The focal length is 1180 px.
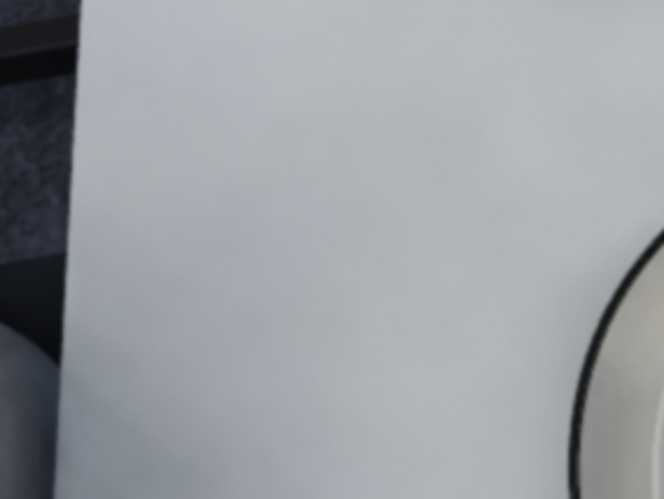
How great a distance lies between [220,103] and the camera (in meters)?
0.391

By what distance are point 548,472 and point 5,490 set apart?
14.6cm

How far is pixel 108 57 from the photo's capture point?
0.412m

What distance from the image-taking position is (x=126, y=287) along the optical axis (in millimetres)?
367

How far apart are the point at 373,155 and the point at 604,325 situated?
10.9 cm

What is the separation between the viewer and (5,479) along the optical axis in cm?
33.9

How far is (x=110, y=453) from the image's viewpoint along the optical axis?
0.343 m

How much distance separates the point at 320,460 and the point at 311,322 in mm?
41

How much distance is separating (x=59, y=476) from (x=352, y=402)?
8.3 cm

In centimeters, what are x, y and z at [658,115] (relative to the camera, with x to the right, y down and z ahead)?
(9.9, -4.1, 35.0)

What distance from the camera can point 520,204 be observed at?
347 millimetres

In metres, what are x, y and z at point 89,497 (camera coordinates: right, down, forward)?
(-0.064, 0.067, 0.339)

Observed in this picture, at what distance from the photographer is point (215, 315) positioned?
355 mm

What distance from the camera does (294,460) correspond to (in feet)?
1.078

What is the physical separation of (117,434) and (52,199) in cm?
103.4

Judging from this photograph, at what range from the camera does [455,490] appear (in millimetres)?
313

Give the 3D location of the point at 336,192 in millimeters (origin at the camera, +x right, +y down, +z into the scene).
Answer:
(2, -18, 365)
